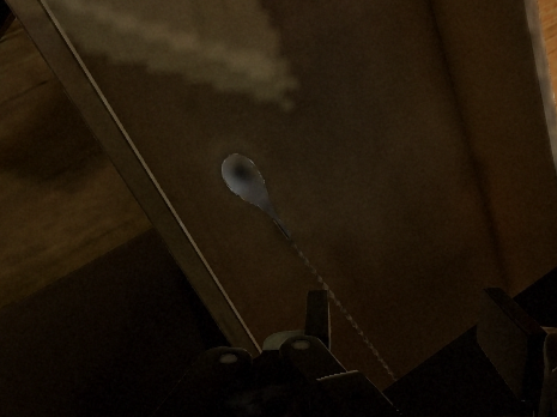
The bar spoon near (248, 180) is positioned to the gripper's left.
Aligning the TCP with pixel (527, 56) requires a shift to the right.
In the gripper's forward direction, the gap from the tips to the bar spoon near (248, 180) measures 16.9 cm.
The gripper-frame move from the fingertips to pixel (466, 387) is 5.5 cm to the right, 8.1 cm down and 6.8 cm forward.
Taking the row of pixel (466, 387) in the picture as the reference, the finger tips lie above it.
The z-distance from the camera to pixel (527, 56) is 29.2 cm.
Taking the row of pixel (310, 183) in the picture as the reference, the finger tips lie below it.
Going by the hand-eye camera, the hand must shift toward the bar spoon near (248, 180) up.
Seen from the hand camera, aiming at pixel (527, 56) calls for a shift up.
